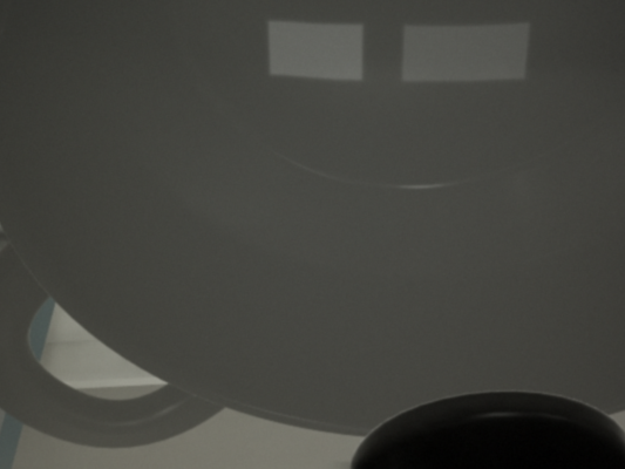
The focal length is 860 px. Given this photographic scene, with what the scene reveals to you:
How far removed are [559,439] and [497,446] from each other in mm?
11

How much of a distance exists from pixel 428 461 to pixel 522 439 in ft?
0.055

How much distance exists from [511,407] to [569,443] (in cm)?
1.3

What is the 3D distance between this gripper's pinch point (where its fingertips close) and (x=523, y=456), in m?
0.025

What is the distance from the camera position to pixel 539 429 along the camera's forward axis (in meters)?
0.144

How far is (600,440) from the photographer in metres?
0.147

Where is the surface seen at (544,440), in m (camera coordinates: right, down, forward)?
(0.039, 0.035, 0.145)

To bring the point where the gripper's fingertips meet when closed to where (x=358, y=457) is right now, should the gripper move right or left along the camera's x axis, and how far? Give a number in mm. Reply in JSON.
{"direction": "left", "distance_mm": 25}

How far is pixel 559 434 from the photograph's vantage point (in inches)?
5.70

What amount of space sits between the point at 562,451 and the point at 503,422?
0.042 feet

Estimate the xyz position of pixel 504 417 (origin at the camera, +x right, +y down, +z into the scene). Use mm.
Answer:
(32, 31, 143)

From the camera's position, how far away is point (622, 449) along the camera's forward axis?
0.151 meters

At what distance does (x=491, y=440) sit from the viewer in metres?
0.145

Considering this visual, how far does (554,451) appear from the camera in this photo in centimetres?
14.7

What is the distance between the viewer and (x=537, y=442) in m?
0.145

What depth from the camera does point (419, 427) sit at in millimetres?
146

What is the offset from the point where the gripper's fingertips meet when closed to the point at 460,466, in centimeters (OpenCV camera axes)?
(-0.8, -1.3, -1.8)

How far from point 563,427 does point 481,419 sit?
14 mm

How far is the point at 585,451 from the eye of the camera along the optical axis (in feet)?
0.486

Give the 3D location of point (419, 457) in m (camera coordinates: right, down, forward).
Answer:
(0.019, 0.039, 0.150)
